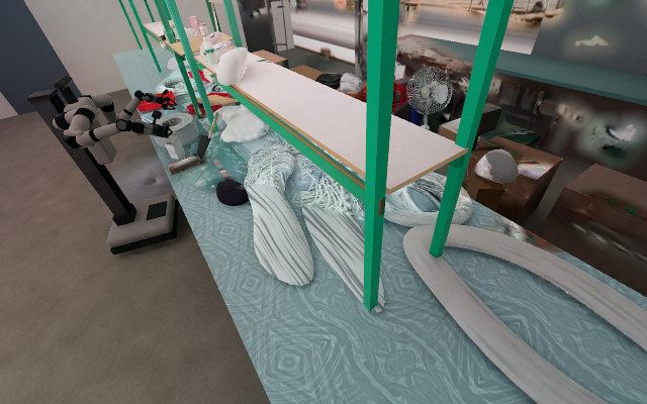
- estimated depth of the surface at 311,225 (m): 1.40
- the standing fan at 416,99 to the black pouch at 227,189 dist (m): 1.66
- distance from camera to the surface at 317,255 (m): 1.28
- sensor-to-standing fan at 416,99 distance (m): 2.38
